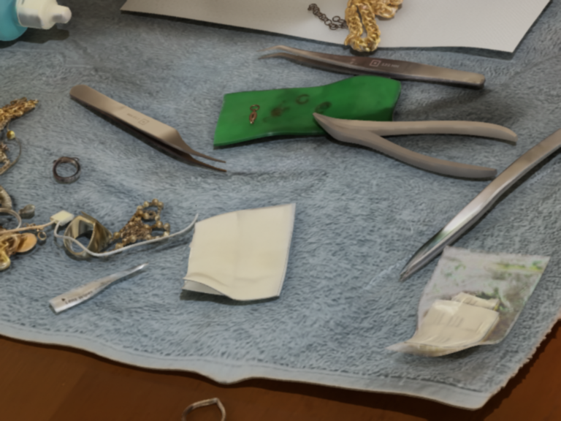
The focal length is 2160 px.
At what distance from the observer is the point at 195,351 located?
916mm

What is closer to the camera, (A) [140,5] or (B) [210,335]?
(B) [210,335]

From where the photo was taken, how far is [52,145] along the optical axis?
1049 millimetres

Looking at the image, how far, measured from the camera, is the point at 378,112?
1010 millimetres

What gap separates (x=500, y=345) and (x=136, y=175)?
0.227 metres

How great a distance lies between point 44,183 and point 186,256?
0.098 m

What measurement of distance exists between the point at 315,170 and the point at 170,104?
0.105 meters

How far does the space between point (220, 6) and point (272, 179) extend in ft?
0.481

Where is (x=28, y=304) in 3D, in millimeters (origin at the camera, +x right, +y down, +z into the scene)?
(-113, 42, 965)

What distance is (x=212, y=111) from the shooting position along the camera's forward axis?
1050 mm

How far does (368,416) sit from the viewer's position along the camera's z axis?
87.7cm

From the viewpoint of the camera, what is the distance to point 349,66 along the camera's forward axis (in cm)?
104.1

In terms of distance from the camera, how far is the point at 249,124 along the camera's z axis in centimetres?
102.7

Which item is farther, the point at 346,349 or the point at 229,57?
the point at 229,57

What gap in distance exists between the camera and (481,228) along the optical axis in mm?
939

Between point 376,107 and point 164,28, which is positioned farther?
point 164,28

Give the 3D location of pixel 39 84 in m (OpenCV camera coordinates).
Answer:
(-0.122, -0.064, 1.097)
